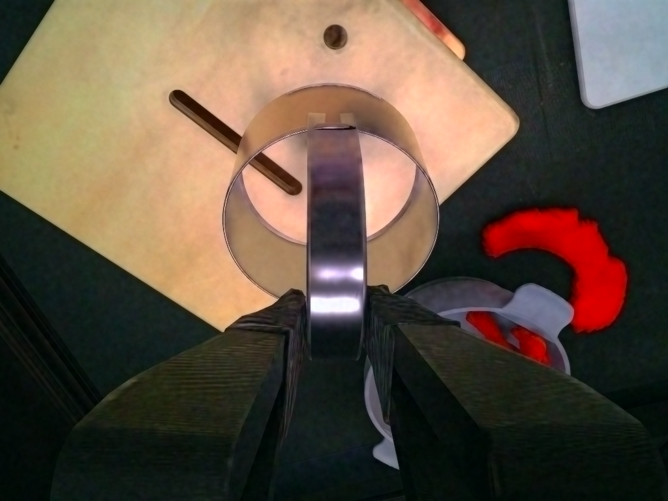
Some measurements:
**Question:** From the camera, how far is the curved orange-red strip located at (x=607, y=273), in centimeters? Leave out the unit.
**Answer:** 39.3

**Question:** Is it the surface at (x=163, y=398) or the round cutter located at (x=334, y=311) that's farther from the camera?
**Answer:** round cutter located at (x=334, y=311)

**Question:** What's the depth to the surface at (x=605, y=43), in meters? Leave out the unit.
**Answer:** 0.325

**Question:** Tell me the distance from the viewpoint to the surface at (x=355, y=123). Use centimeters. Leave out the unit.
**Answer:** 15.8

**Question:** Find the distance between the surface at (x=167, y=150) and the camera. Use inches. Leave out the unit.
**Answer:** 9.4

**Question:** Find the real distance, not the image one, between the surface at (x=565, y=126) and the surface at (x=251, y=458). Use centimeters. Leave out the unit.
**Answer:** 31.4

